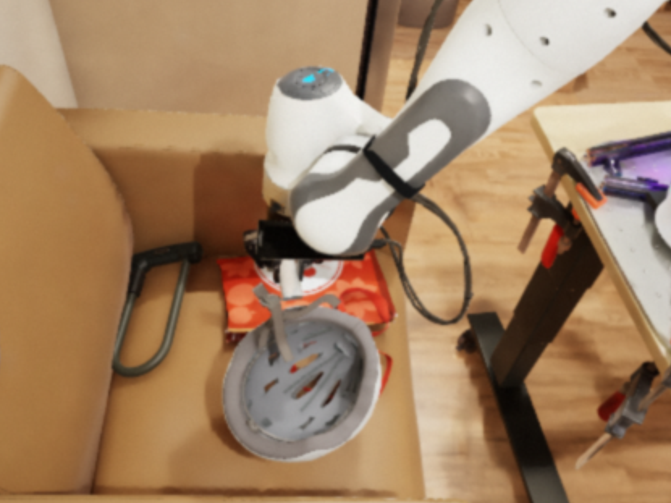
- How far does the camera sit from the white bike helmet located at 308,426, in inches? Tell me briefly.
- Close to 38.8 in.
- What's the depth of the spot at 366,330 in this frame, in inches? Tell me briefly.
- 38.4 in or so.
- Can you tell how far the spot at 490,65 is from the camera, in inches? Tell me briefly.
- Roughly 20.6 in from the viewpoint.
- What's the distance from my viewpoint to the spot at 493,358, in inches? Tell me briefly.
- Roughly 60.5 in from the viewpoint.
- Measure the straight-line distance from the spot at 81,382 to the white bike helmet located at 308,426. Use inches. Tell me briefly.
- approx 13.1 in
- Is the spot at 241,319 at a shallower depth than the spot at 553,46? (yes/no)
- no
